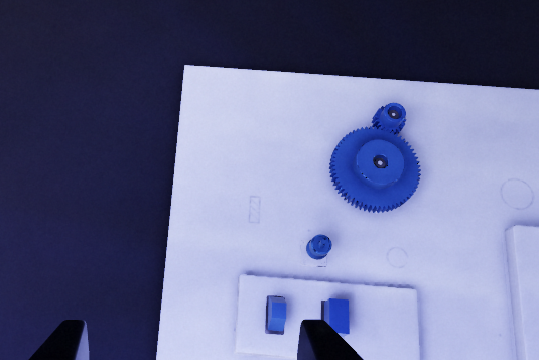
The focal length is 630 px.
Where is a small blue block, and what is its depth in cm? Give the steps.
Pixel: (280, 321)
Endpoints: (275, 330), (277, 297)
Apparent size = √((277 − 275)² + (330 − 297)²) = 33 px
Physical size ≈ 2.1 cm
Distance = focal length × physical size / apparent size = 630 × 2.1 / 33 = 40.1 cm
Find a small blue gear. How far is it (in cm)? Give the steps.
Pixel: (378, 120)
Endpoints: (385, 131), (395, 103)
Apparent size = √((395 − 385)² + (131 − 103)²) = 30 px
Physical size ≈ 2.1 cm
Distance = focal length × physical size / apparent size = 630 × 2.1 / 30 = 44.1 cm
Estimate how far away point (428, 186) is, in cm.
45.0
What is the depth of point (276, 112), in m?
0.47
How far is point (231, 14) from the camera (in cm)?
51.0
